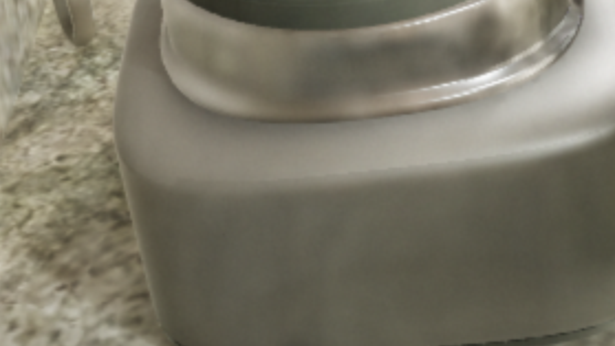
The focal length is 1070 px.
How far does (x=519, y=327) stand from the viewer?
0.319 m

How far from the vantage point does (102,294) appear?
0.374 m

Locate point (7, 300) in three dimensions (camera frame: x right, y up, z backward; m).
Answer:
(-0.106, -0.045, -0.378)

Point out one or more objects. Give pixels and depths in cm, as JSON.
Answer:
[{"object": "grey appliance", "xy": [446, 65], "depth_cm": 28.6}]

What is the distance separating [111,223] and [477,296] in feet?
0.499

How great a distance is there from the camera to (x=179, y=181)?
0.961 feet

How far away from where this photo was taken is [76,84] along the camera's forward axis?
0.477m

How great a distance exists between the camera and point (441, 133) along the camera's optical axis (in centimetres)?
28.6

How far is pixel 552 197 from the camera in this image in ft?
0.953

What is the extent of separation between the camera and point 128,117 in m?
0.313

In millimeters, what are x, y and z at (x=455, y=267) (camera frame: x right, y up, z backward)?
(41, -26, -304)

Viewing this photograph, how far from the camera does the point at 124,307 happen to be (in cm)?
36.8

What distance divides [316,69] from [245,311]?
77 mm
